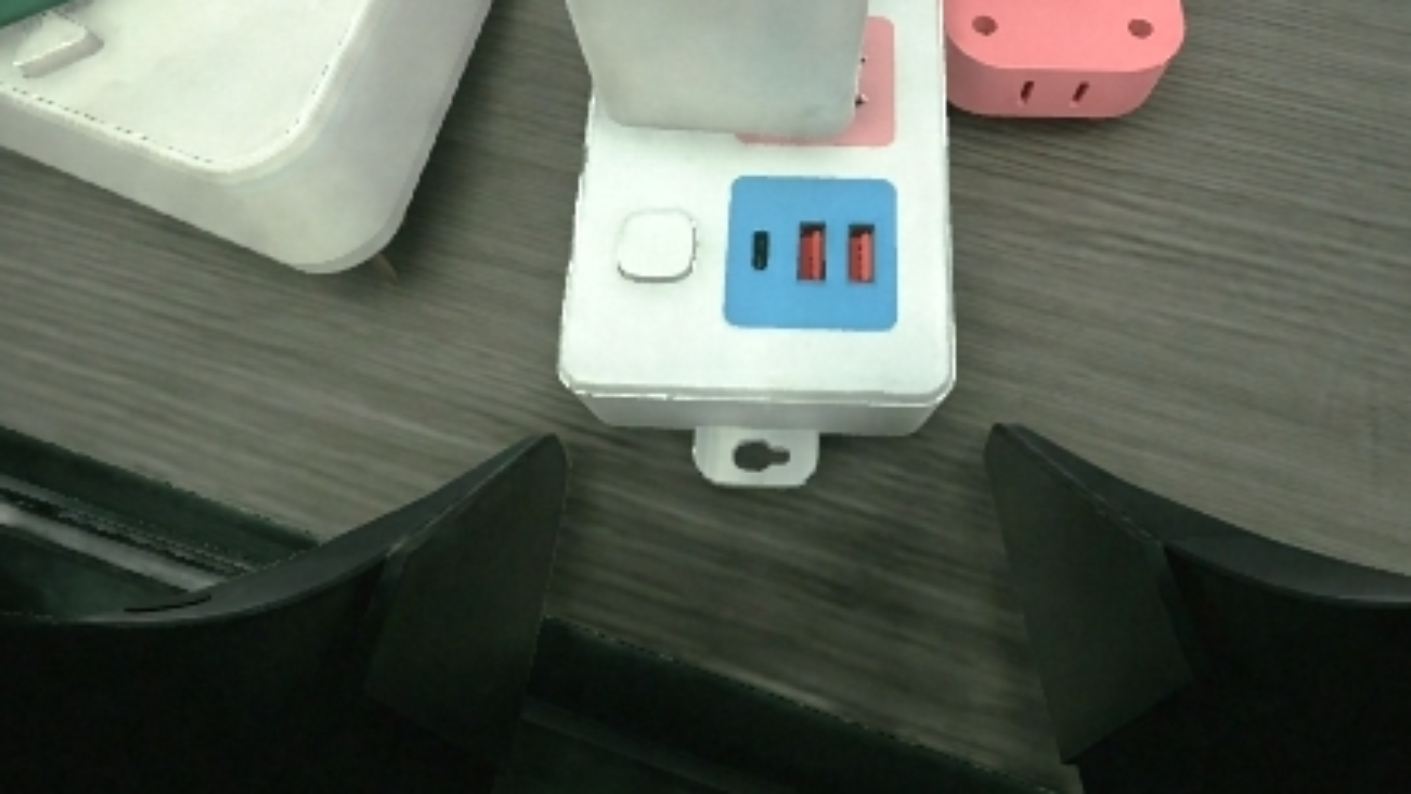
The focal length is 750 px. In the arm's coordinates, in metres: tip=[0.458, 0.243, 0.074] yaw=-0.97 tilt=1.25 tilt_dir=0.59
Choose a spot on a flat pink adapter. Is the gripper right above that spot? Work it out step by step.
Flat pink adapter: pixel (1051, 11)
Where the gripper would land: (770, 453)
Gap right in the picture ≈ 0.069 m
Gap up in the picture ≈ 0.099 m
Picture right, in the arm's axes = (cos(yaw), sin(yaw)) = (cos(-0.97), sin(-0.97)) = (0.565, -0.825)
Picture up, in the arm's axes = (-sin(yaw), cos(yaw)) = (0.825, 0.565)
Move = gap right × picture right + gap up × picture up = 0.069 × (0.565, -0.825) + 0.099 × (0.825, 0.565) = (0.121, -0.001) m
Target = tip + move = (0.458, 0.243) + (0.121, -0.001) = (0.579, 0.242) m
Distance to move = √(0.121² + (-0.001)²) = 0.121 m
Lined up (within 0.02 m)? 0.121 ≥ 0.02, so no
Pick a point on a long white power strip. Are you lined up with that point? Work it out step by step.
Long white power strip: pixel (671, 222)
Where the gripper would land: (770, 453)
Gap right in the picture ≈ -0.018 m
Gap up in the picture ≈ 0.040 m
Picture right, in the arm's axes = (cos(yaw), sin(yaw)) = (cos(-0.97), sin(-0.97)) = (0.565, -0.825)
Picture up, in the arm's axes = (-sin(yaw), cos(yaw)) = (0.825, 0.565)
Move = gap right × picture right + gap up × picture up = -0.018 × (0.565, -0.825) + 0.040 × (0.825, 0.565) = (0.023, 0.037) m
Target = tip + move = (0.458, 0.243) + (0.023, 0.037) = (0.481, 0.280) m
Distance to move = √(0.023² + 0.037²) = 0.044 m
Lined up (within 0.02 m)? 0.044 ≥ 0.02, so no
